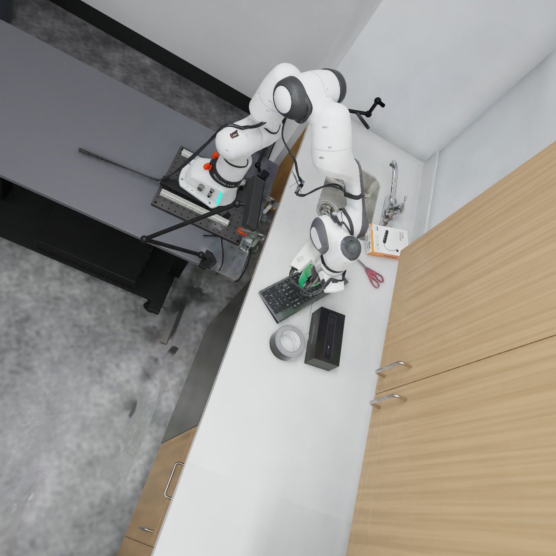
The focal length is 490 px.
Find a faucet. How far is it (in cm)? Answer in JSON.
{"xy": [394, 182], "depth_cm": 212.5}
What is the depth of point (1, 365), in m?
2.113
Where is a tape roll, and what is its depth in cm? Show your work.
Position in the image: (276, 347)
Edges: (272, 353), (302, 333)
Size in pixels = sqrt((302 - 272)^2 + (353 - 333)^2) = 36 px
Physical size ≈ 12.6 cm
Depth = focal length * physical size / size in pixels = 490 * 12.6 / 36 = 171.5 cm
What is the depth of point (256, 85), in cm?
309.1
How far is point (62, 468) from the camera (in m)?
2.055
